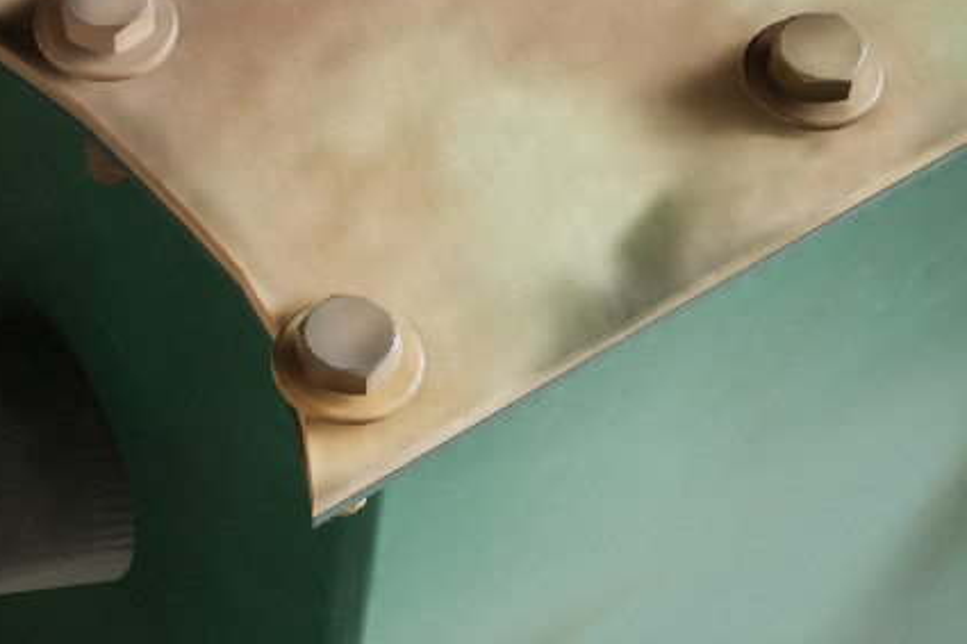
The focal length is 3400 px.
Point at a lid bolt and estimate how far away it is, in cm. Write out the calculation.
Location: (358, 342)
Edges: (298, 337), (402, 352)
Size in the image = sqrt((402 - 298)^2 + (352 - 337)^2) = 105 px
True size ≈ 1.6 cm
Depth = focal length * true size / size in the image = 3400 * 1.6 / 105 = 51.8 cm
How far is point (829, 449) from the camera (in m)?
0.747
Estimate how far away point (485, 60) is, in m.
0.570
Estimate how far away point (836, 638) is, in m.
0.835
